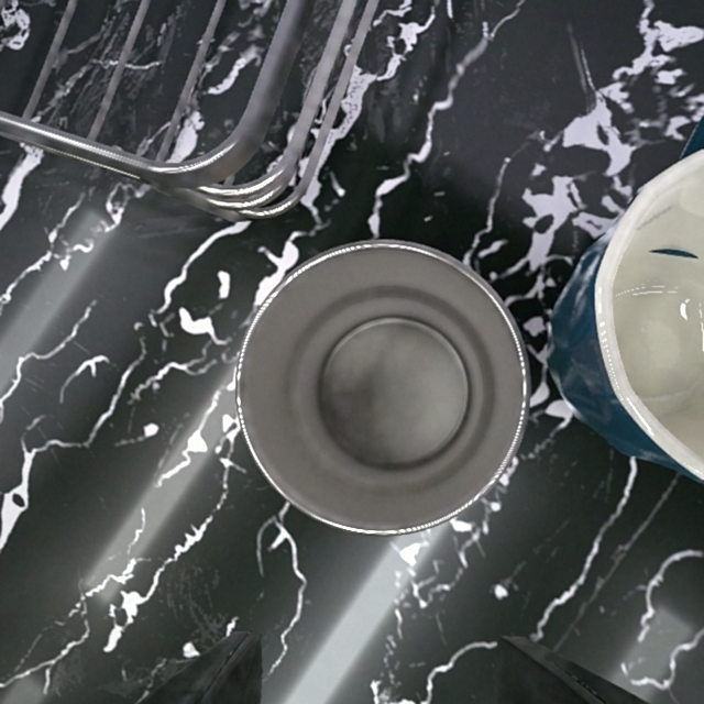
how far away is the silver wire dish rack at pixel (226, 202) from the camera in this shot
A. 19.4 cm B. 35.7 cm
A
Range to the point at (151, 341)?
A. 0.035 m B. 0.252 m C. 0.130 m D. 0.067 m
B
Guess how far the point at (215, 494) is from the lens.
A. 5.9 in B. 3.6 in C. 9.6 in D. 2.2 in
C
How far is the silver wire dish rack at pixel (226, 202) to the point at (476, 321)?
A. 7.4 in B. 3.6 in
B
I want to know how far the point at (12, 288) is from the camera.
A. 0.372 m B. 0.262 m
B
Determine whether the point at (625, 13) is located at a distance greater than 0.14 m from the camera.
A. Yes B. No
A
